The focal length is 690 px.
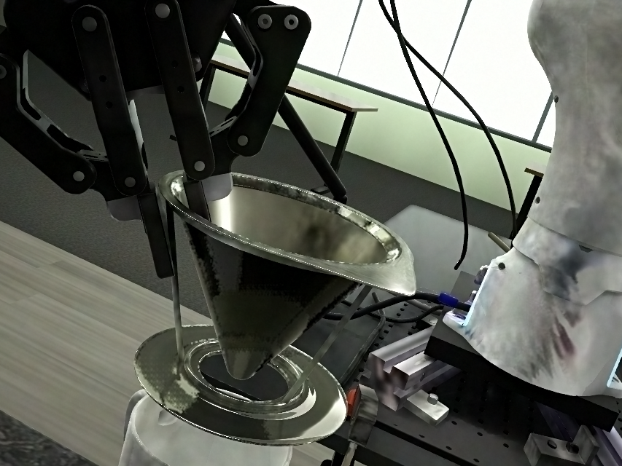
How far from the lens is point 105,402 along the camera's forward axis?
6.479 feet

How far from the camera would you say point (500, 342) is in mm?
669

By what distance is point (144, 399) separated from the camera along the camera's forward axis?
0.336m

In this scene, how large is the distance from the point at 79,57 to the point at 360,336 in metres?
0.619

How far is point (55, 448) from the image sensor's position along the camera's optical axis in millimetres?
417

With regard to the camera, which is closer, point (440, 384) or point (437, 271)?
point (440, 384)

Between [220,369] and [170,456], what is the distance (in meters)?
0.274

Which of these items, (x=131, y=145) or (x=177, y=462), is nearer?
(x=131, y=145)

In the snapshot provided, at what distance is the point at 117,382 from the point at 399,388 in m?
1.603

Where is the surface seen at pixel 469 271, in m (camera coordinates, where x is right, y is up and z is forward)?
(0.290, -0.072, 1.266)

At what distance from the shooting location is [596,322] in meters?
0.649

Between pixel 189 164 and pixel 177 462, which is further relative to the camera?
pixel 177 462

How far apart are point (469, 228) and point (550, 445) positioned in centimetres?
106.0

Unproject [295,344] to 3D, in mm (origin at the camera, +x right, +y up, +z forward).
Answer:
(-17, -121, 743)

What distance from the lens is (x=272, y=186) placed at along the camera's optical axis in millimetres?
338

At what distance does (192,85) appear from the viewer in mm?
250

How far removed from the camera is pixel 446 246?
140.9 cm
